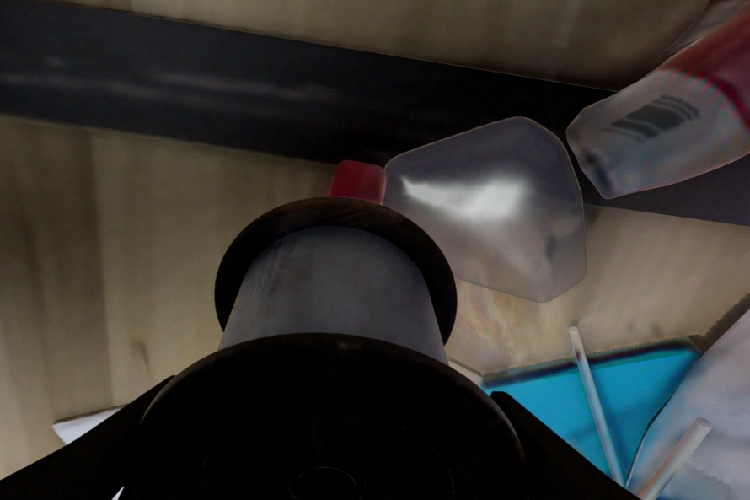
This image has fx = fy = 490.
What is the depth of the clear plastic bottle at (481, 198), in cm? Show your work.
Real span ≈ 6.5 cm
Edges: (459, 133), (515, 296)
Apparent span = √((515 − 459)² + (296 − 133)²) = 172 px
Distance = focal length × real span ÷ apparent span = 490 × 6.5 ÷ 172 = 18.5 cm
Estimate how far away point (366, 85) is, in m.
0.196
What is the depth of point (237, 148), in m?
0.212
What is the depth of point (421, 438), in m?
0.077
